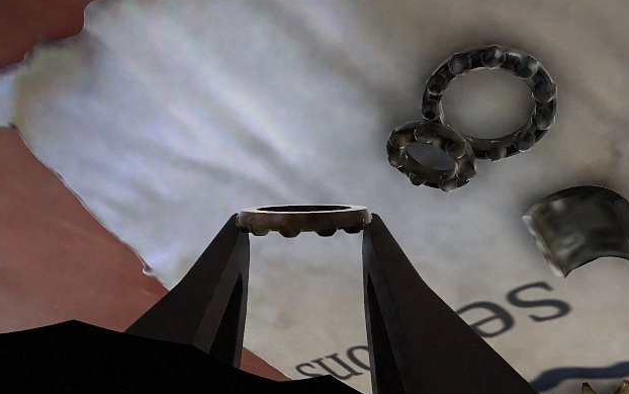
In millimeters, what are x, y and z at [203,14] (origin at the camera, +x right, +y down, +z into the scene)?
(-31, -50, 139)

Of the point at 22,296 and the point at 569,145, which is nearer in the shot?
the point at 569,145

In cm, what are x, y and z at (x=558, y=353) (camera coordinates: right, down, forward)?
(9.2, 5.9, 18.9)

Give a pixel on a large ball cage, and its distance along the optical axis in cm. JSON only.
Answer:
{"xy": [537, 79], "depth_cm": 12.0}

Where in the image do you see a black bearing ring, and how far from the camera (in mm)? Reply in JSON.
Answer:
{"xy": [300, 220], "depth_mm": 107}

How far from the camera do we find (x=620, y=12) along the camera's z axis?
0.349ft

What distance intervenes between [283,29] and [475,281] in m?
0.107

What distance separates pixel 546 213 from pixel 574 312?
53 millimetres

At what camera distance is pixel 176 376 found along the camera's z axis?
0.056 ft

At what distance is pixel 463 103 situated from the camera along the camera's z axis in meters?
0.132

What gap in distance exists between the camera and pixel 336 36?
13.1cm

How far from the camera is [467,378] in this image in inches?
2.83

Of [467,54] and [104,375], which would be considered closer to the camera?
[104,375]

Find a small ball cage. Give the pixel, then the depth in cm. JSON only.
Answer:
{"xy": [428, 135], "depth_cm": 12.8}

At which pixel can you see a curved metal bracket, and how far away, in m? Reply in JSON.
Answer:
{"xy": [564, 217], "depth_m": 0.141}

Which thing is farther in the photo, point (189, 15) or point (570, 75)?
point (189, 15)

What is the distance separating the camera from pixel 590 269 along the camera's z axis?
15.6 centimetres

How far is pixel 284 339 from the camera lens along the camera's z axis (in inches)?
9.69

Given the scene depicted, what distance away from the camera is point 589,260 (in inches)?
5.87

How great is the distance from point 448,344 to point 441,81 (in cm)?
7.0
